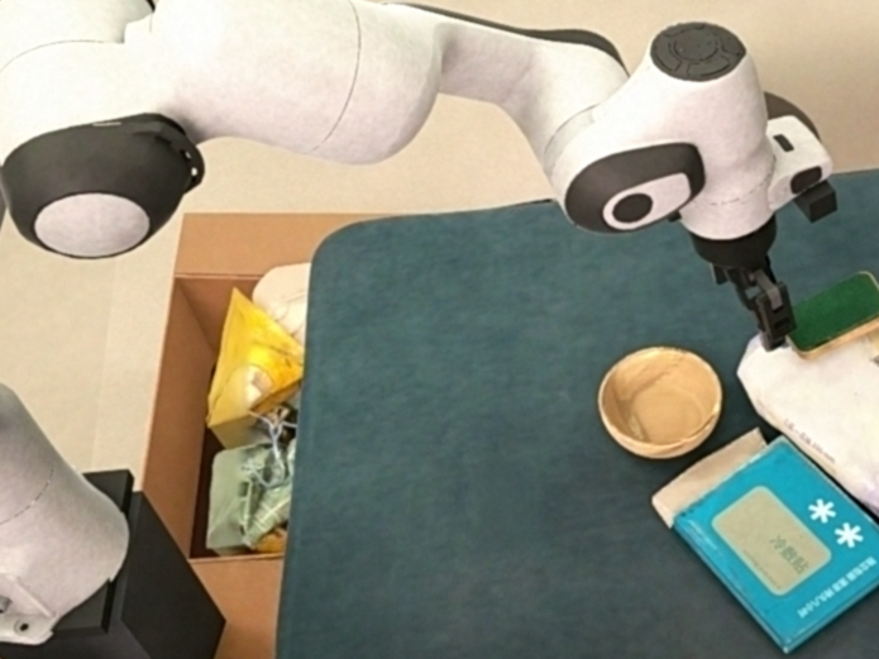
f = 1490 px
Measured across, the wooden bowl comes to 12 cm.
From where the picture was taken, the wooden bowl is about 146 cm away.
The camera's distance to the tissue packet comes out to 139 cm.
